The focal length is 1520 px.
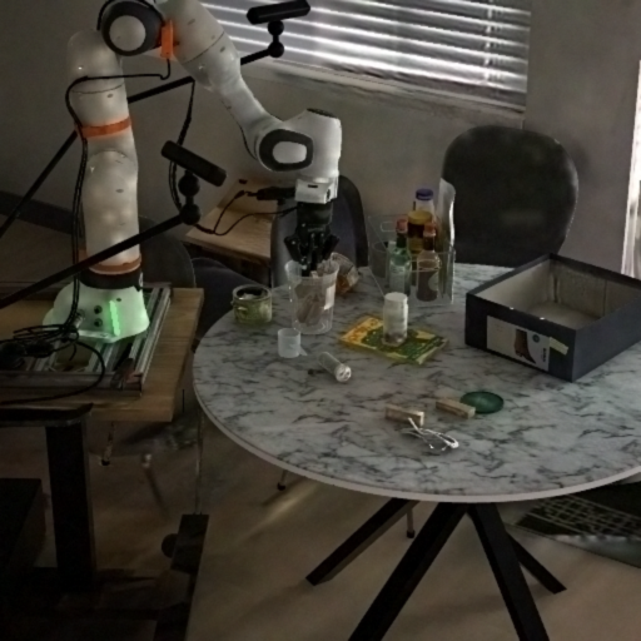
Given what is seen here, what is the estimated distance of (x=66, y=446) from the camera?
3.33m

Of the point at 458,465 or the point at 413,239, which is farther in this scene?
the point at 413,239

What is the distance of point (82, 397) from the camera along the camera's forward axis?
3.03 metres

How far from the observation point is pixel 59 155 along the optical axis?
361.5 cm

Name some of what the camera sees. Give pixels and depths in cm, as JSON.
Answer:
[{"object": "wooden block", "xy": [392, 413], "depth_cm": 287.5}, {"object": "dark open box", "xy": [552, 317], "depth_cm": 330.6}, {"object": "green round lid", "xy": [488, 407], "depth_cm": 292.1}, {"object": "round container", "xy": [251, 317], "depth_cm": 326.3}, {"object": "yellow picture book", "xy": [425, 344], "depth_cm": 316.5}]

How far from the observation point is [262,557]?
3789 mm

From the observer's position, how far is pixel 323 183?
10.174 ft

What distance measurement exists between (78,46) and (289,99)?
2.04 meters

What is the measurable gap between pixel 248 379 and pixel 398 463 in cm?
43.8

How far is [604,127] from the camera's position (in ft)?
14.15

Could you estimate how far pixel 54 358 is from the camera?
3.16 meters

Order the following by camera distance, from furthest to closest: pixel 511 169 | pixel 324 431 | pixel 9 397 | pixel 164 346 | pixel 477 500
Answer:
pixel 511 169, pixel 164 346, pixel 9 397, pixel 324 431, pixel 477 500

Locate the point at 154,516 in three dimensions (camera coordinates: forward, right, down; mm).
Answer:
(3964, -434, 512)

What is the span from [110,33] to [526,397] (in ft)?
3.49

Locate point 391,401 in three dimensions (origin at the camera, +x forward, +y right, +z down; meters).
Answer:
(2.955, 0.138, 0.157)

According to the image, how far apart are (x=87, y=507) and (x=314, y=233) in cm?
82.2

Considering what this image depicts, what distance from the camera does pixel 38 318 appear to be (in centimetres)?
337.6

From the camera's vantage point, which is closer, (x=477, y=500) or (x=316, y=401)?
(x=477, y=500)
